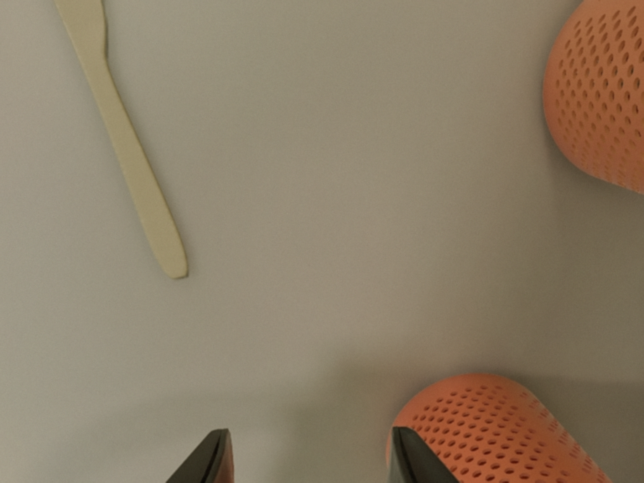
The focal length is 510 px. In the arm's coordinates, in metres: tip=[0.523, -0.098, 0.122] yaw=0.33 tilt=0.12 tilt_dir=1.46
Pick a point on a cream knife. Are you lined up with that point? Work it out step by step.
Cream knife: at (91, 56)
Spot straight below the gripper: (293, 242)
Gap right in the picture: about -0.074 m
Gap up in the picture: about 0.076 m
Picture right, in the arm's axes = (cos(yaw), sin(yaw)) = (cos(0.33), sin(0.33)) = (0.946, 0.324)
Picture up, in the arm's axes = (-sin(yaw), cos(yaw)) = (-0.324, 0.946)
Move = gap right * picture right + gap up * picture up = -0.074 * (0.946, 0.324) + 0.076 * (-0.324, 0.946) = (-0.095, 0.048) m
New position = tip + move = (0.523, -0.098) + (-0.095, 0.048) = (0.428, -0.050) m
Length of the move = sqrt((-0.095)^2 + 0.048^2) = 0.106 m
Lined up (within 0.02 m)? 0.106 >= 0.02, so no
